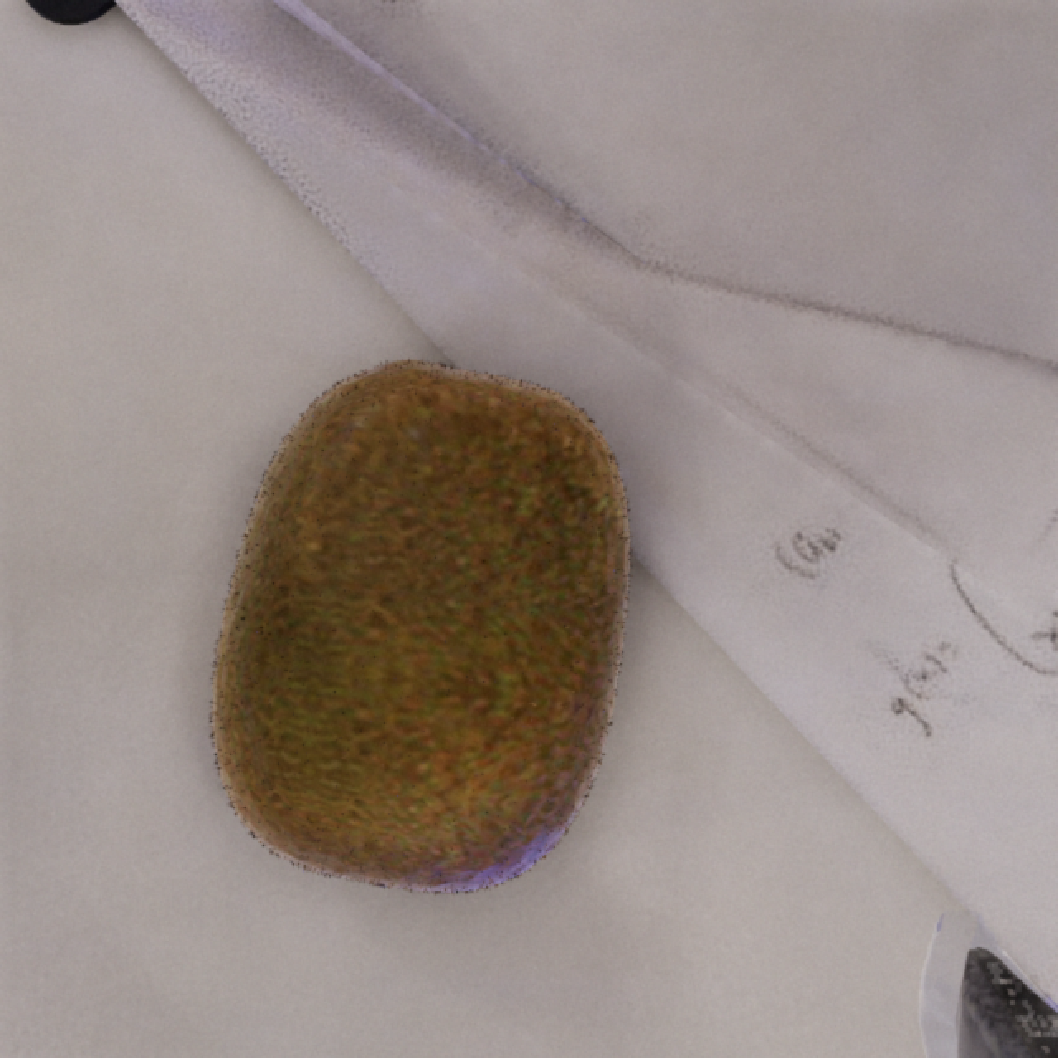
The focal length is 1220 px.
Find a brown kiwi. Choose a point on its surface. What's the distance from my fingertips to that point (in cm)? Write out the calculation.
Where the fingertips would meet: at (399, 1003), depth ≈ 10.2 cm
Brown kiwi: at (498, 652), depth ≈ 13.6 cm
Forward = object depth − fingertip depth = 13.6 − 10.2 = 3.4 cm
Right of the fingertips ≈ 0.8 cm
Down from the fingertips ≈ -2.6 cm
Distance = √(forward² + right² + down²) = √(3.4² + 0.8² + (-2.6)²) = 4.4 cm
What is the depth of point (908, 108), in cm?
19.2
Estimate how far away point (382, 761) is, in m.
0.134
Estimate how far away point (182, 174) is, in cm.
20.2
